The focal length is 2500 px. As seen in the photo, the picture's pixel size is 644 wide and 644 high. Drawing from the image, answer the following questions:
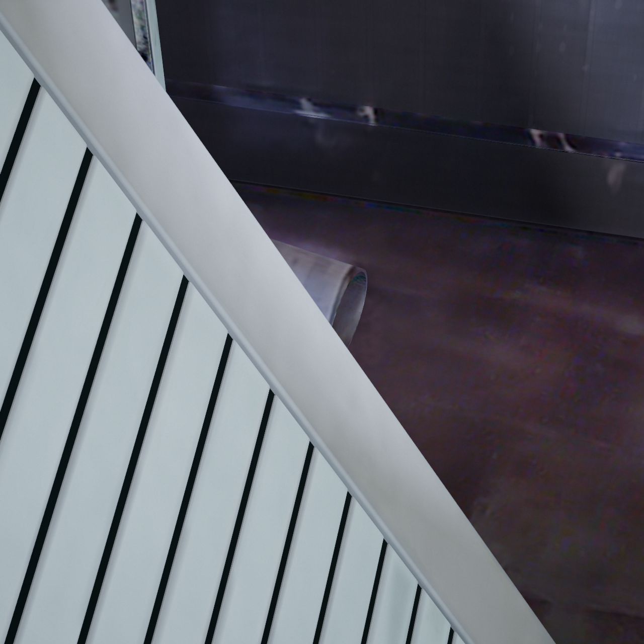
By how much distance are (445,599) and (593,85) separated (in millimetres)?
530

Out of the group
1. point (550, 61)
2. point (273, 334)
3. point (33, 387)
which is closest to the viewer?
point (33, 387)

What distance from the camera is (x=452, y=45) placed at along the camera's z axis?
1.421 metres

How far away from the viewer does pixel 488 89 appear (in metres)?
1.446

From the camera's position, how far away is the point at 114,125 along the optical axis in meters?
0.781

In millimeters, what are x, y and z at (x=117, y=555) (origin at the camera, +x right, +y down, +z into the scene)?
(-63, 71, 763)

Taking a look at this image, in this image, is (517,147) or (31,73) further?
(517,147)

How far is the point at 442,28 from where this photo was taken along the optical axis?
1412mm

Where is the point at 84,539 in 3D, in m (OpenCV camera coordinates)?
(-0.071, 0.065, 0.748)

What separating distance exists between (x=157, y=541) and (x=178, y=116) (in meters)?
0.140

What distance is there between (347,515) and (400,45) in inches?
22.54

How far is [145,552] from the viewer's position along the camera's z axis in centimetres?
77.8

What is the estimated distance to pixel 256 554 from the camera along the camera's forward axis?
2.761 ft

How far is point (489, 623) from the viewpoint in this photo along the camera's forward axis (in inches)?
39.42

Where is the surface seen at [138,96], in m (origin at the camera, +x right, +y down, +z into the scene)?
(-0.058, -0.072, 0.795)

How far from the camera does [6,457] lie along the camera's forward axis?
0.715 metres

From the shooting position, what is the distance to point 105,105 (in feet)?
2.549

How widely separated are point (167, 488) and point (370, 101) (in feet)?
2.329

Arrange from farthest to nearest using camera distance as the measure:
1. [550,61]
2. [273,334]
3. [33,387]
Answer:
[550,61]
[273,334]
[33,387]

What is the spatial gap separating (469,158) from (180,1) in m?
0.195

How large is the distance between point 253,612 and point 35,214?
172 millimetres

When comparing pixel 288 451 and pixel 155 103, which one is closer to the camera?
pixel 155 103

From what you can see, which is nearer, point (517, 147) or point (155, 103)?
point (155, 103)
